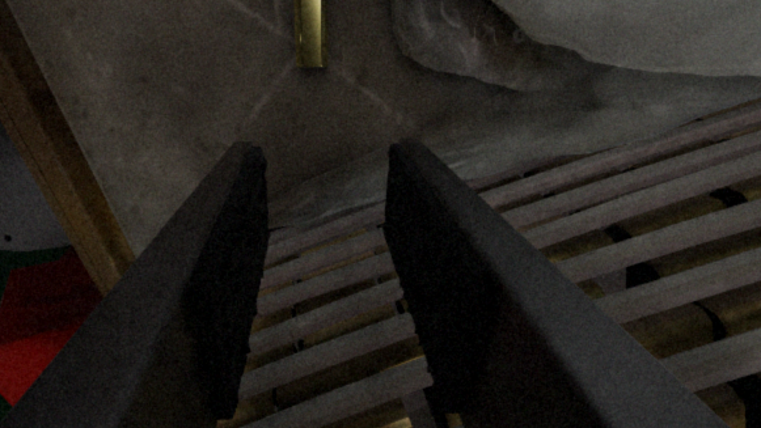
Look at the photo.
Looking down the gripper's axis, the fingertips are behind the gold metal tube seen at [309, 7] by 14.2 centimetres.
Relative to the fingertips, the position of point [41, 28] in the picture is higher.
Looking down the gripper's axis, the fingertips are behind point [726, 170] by 5.8 centimetres.
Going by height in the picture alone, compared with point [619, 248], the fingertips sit higher.
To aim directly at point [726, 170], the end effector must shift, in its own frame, down.
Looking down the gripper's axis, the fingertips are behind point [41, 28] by 15.4 centimetres.
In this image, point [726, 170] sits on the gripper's right.
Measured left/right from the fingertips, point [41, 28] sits 14.1 centimetres to the left.
